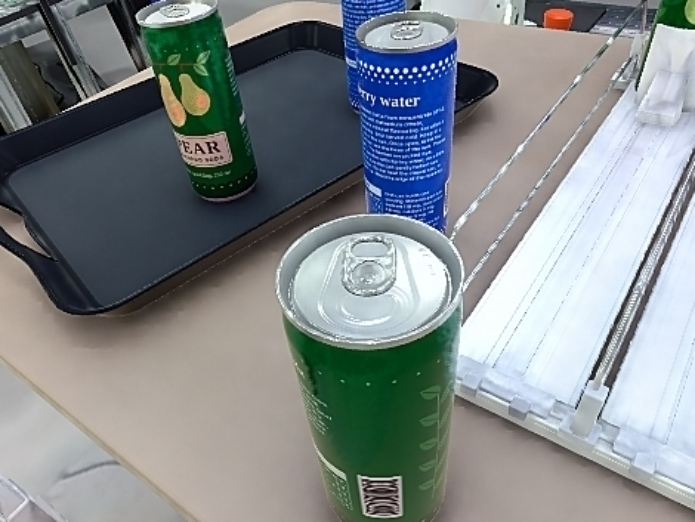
Along the camera's viewing axis, the green soda can @ (365, 283) is 14.6 centimetres out.
Looking at the surface at (459, 277) and the surface at (598, 490), what sits nearer the lens is the surface at (459, 277).
The surface at (578, 8) has a depth from the camera of 99.3 centimetres.
